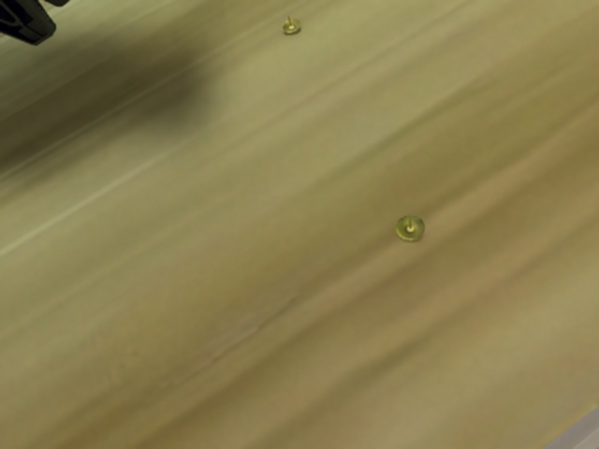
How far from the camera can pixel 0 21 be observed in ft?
0.603

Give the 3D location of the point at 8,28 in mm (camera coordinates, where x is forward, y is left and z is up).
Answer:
(191, 116, 78)

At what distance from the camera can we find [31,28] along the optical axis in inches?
7.43

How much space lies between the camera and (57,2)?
20.7 centimetres

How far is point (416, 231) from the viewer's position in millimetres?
173

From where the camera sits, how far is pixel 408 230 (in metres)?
0.174

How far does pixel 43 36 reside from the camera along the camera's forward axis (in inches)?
7.51

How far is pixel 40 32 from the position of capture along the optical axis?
0.625ft

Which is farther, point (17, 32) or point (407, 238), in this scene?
point (17, 32)

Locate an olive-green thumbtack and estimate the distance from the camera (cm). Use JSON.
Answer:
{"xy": [411, 228], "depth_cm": 17.3}

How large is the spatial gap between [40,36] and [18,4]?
13 millimetres

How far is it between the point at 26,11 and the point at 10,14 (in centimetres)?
1.2

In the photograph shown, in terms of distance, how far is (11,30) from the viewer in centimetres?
19.1

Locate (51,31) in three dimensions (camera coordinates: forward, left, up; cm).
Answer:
(18.8, 9.8, 7.6)
